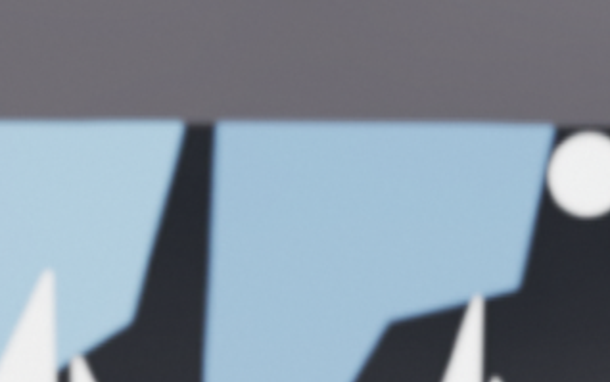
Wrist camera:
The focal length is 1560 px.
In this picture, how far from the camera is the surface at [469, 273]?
The camera is 11.5cm from the surface at [469, 273].
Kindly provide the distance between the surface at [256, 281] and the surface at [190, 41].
Roughly 1.8cm in a straight line.
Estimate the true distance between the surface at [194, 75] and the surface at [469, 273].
Estimated: 2.5cm.
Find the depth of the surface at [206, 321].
Maybe 11.6cm.
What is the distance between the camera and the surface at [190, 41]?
About 11.3cm.
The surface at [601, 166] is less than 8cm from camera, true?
no
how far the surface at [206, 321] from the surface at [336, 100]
It's about 1.9cm.
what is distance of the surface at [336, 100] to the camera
About 11.3cm from the camera.
